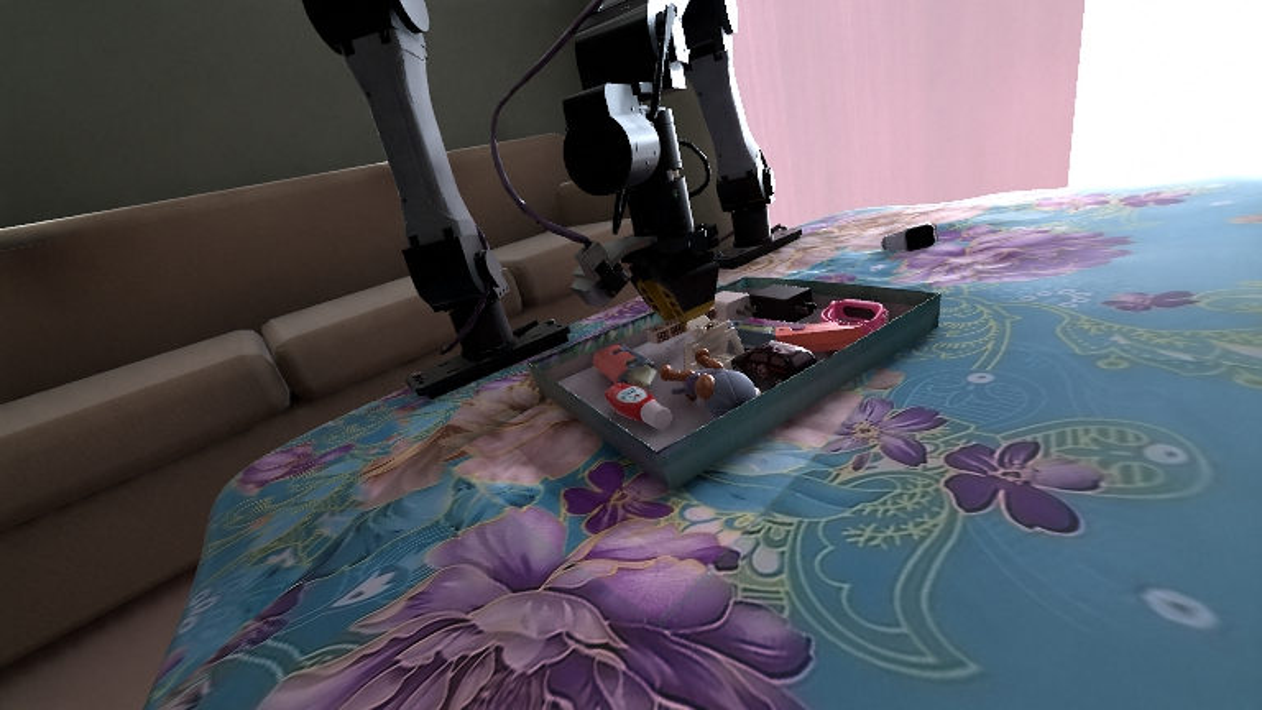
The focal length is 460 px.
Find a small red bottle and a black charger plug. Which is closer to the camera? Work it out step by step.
Small red bottle: at (628, 405), depth ≈ 36.2 cm
Black charger plug: at (791, 311), depth ≈ 47.4 cm
Compare the depths: 36.2 < 47.4
Closer to the camera: small red bottle
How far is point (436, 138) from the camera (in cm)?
48.6
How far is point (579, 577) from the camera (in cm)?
23.3
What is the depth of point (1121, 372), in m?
0.279
